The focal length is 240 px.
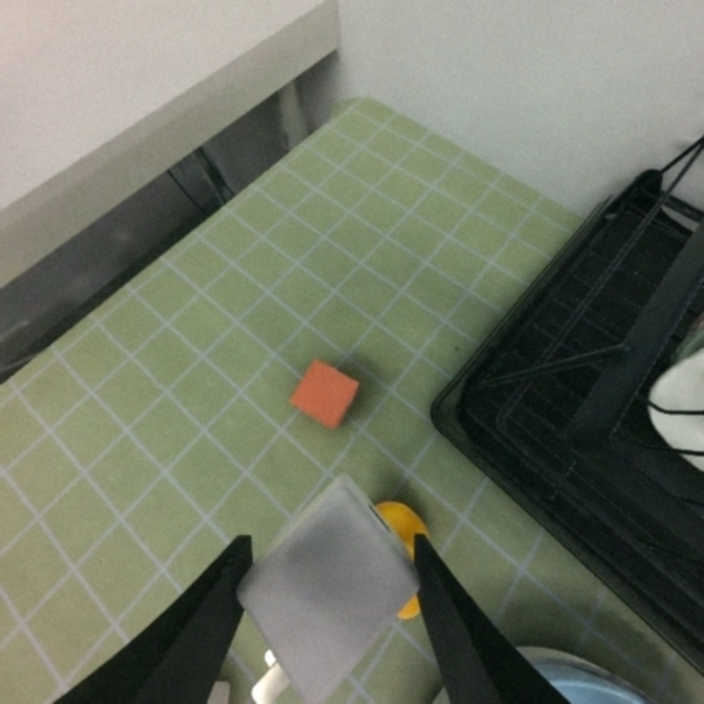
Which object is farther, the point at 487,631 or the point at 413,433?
the point at 413,433

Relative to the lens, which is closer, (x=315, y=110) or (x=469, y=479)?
(x=469, y=479)

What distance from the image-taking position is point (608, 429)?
6.4 centimetres

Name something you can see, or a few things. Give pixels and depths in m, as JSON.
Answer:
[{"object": "white box", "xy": [312, 624], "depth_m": 0.081}, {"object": "black dish rack", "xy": [561, 349], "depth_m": 0.192}, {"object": "orange cube", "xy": [319, 391], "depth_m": 0.161}]

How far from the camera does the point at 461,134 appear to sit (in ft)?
0.949

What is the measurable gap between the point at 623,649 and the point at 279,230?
1.325ft

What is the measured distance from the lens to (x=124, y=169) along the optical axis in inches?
9.01

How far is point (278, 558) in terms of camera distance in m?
0.086

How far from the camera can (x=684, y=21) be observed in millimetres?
158

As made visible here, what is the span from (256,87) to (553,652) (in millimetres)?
538

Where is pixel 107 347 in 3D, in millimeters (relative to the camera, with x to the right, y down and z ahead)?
(-211, -4, 208)

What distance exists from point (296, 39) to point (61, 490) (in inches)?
19.17

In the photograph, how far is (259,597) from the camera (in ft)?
0.272

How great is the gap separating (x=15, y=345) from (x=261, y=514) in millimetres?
1460

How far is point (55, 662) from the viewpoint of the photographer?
153mm

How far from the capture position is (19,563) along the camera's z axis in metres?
0.167

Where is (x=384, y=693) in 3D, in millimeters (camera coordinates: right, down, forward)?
(20, 209, 147)

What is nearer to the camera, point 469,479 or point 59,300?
point 469,479
